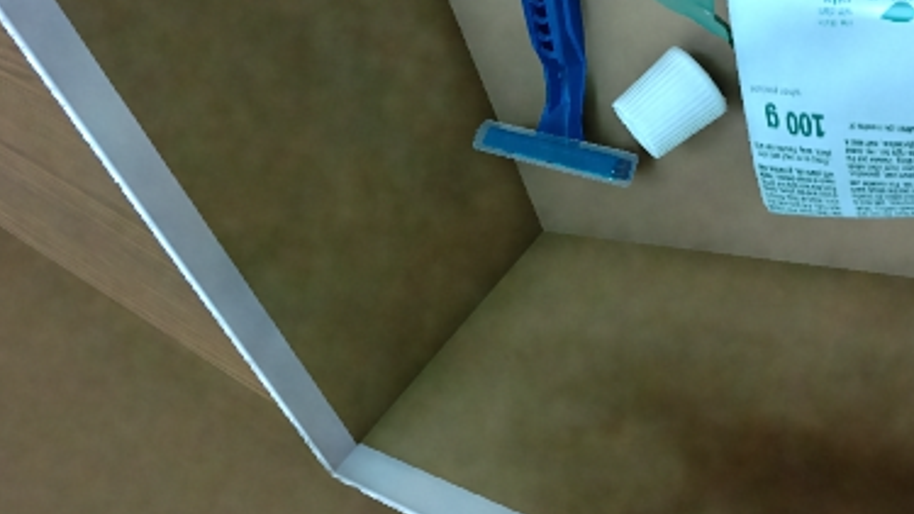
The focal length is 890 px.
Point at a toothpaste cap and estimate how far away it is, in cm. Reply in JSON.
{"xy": [690, 93], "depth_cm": 18.4}
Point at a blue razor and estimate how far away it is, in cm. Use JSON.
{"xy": [564, 147], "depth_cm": 21.5}
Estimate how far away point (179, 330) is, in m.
0.64
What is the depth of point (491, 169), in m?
0.25
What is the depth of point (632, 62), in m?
0.21
